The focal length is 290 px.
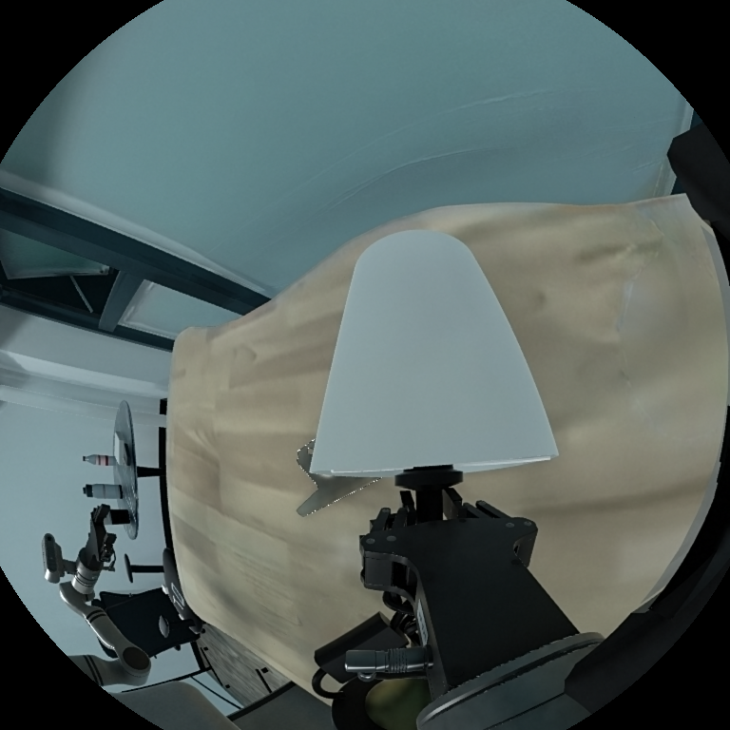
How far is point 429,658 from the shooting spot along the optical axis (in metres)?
0.052

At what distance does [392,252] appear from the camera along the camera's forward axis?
0.188m

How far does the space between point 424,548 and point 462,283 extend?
0.145 meters

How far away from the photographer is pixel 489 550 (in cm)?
9.7

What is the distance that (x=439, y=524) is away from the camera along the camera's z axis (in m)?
0.126

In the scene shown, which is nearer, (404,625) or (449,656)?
(449,656)

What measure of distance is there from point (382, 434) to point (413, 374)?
0.102ft

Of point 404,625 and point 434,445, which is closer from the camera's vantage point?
point 434,445

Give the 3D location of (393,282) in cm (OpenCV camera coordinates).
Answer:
(1.8, -5.0, 16.9)

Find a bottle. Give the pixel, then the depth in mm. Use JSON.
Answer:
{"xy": [115, 491], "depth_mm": 1076}

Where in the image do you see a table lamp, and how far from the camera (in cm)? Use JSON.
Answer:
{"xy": [437, 403], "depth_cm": 11.7}

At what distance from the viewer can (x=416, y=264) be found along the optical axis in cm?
17.2

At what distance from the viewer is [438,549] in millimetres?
103

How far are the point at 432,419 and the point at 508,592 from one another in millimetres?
76

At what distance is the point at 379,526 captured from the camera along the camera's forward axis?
13.6 cm

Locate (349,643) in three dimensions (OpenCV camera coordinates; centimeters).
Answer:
(-1.0, 17.1, 11.6)

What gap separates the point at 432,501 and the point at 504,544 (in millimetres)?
66

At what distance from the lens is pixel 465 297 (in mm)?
155

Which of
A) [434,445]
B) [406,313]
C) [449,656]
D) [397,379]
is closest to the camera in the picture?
[449,656]
